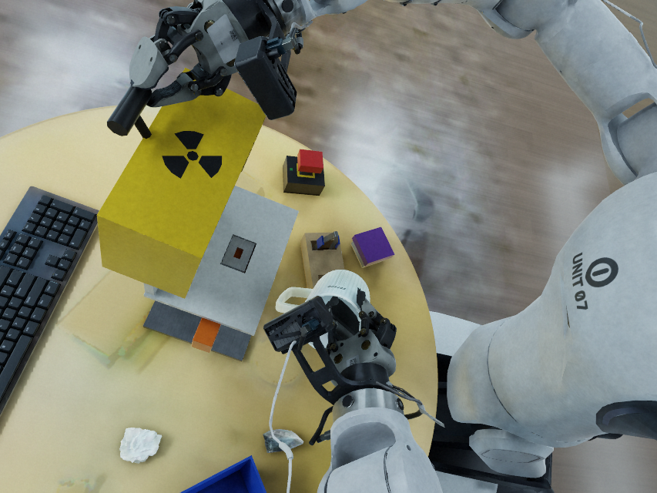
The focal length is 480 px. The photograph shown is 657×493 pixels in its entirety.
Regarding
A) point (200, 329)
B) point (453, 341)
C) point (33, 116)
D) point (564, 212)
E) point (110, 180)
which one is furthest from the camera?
point (564, 212)

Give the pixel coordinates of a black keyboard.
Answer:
[23,302]

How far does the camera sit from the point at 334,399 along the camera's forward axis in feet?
1.698

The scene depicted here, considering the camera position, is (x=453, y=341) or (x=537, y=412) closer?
(x=537, y=412)

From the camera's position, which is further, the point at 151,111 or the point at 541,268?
the point at 541,268

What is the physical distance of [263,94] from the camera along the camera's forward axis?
43.6cm

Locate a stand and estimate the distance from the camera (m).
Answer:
[178, 209], 0.495 m

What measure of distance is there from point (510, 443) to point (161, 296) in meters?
0.644

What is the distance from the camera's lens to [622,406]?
516mm

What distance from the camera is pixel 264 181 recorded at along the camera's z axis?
1.022 m

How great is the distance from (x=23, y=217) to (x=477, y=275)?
1.652 m

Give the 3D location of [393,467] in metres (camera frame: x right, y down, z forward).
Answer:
(0.056, 0.190, 0.414)

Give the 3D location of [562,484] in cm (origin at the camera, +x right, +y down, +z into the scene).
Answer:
(84.2, 85.8, 174.3)

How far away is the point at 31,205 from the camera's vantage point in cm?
83.9

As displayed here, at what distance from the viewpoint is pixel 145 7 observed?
2.069 m

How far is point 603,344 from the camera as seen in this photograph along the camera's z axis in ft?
1.679

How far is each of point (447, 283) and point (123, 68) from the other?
155.4 cm

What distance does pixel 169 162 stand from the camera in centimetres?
51.0

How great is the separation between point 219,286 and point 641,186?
1.795 ft
